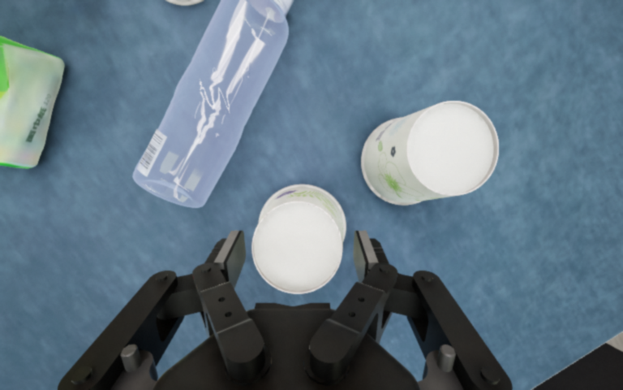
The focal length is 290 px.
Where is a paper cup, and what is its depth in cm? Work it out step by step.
Pixel: (305, 225)
Endpoints: (256, 228), (342, 249)
Apparent size = √((342 - 256)² + (249 - 228)²) = 89 px
True size ≈ 5.2 cm
Distance = focal length × true size / apparent size = 290 × 5.2 / 89 = 16.9 cm
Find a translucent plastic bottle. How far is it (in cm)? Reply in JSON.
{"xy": [179, 176], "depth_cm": 19.7}
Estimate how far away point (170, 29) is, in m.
0.24
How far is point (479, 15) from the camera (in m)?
0.24
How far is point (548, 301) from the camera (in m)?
0.25
